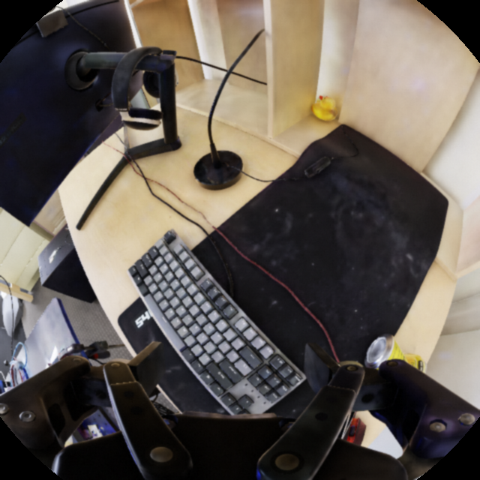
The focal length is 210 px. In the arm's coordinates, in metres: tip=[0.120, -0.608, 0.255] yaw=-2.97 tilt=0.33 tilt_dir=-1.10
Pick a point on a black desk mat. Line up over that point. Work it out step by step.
Black desk mat: at (377, 264)
Going straight down, the gripper lands at: (250, 340)
Error right in the image ~ 0.253 m
Error up in the image ~ 0.118 m
Image right, in the arm's axes = (cos(yaw), sin(yaw)) = (cos(-2.97), sin(-2.97)) = (-0.985, -0.171)
Image up, in the arm's axes = (-sin(yaw), cos(yaw)) = (0.171, -0.985)
Move = error right * image right + error up * image up = 0.253 * (-0.985, -0.171) + 0.118 * (0.171, -0.985) = (-0.229, -0.159) m
Goal = tip + move = (0.120, -0.608) + (-0.229, -0.159) = (-0.109, -0.767) m
Distance to move = sqrt((-0.229)**2 + (-0.159)**2) = 0.279 m
Lined up already (within 0.02 m)? 0.279 >= 0.02, so no
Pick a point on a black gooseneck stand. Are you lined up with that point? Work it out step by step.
Black gooseneck stand: at (212, 168)
Going straight down, the gripper lands at: (250, 340)
Error right in the image ~ -0.081 m
Error up in the image ~ 0.364 m
Image right, in the arm's axes = (cos(yaw), sin(yaw)) = (cos(-2.97), sin(-2.97)) = (-0.985, -0.171)
Image up, in the arm's axes = (-sin(yaw), cos(yaw)) = (0.171, -0.985)
Move = error right * image right + error up * image up = -0.081 * (-0.985, -0.171) + 0.364 * (0.171, -0.985) = (0.142, -0.345) m
Goal = tip + move = (0.120, -0.608) + (0.142, -0.345) = (0.262, -0.953) m
Distance to move = sqrt(0.142**2 + (-0.345)**2) = 0.373 m
Lined up (within 0.02 m)? 0.373 >= 0.02, so no
